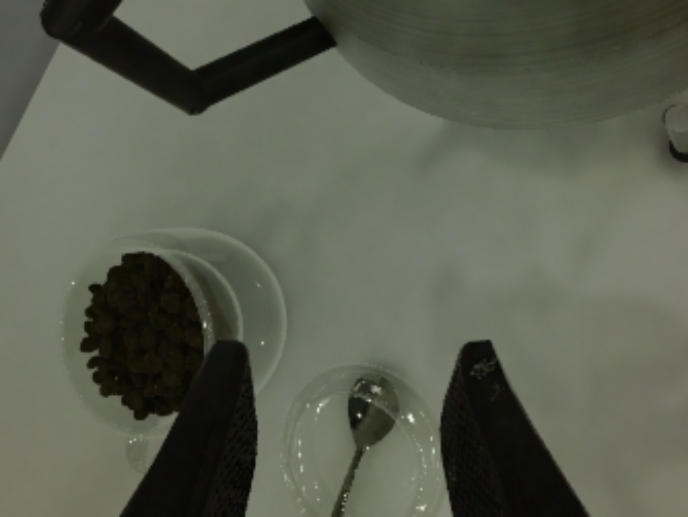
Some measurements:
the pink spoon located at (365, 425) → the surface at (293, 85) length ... 18 centimeters
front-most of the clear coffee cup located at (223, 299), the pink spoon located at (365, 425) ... The clear coffee cup
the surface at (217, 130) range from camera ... 35 centimeters
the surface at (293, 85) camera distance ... 33 centimeters
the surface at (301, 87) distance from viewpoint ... 33 centimeters
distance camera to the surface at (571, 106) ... 10 centimeters
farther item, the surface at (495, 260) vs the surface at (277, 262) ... The surface at (277, 262)
